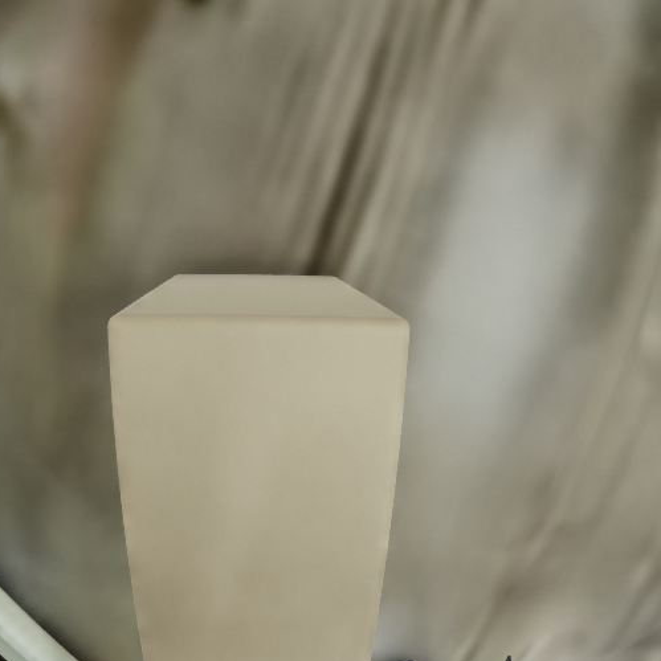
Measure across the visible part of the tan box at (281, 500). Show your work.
True size ≈ 5.6 cm
Edges: (120, 500), (393, 500)
Size in pixels = 393 - 120 = 273 px
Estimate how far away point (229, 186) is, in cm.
17.6
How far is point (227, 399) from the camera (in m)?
0.10
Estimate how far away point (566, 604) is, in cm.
23.5
